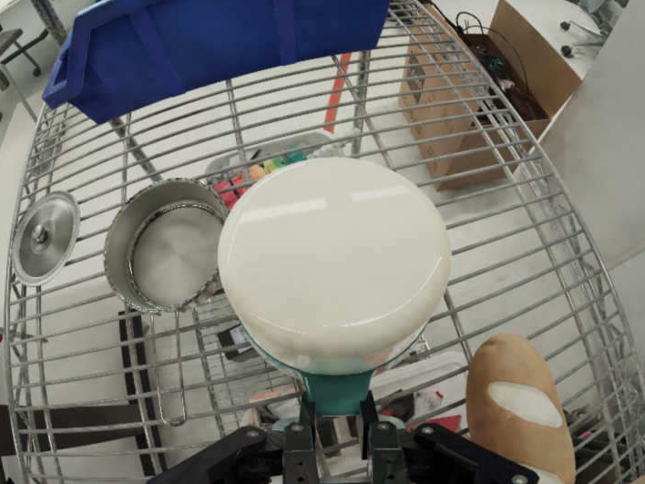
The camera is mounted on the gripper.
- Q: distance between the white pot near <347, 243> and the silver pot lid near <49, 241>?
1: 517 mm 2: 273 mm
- 2
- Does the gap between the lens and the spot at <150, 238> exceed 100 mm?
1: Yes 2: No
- 1
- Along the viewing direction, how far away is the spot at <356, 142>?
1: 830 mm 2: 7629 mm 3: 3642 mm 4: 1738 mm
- 1
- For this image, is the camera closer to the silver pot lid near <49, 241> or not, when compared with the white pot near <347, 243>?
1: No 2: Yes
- 1
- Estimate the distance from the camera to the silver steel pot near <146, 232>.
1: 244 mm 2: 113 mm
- 1
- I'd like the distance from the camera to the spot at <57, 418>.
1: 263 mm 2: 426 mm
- 2
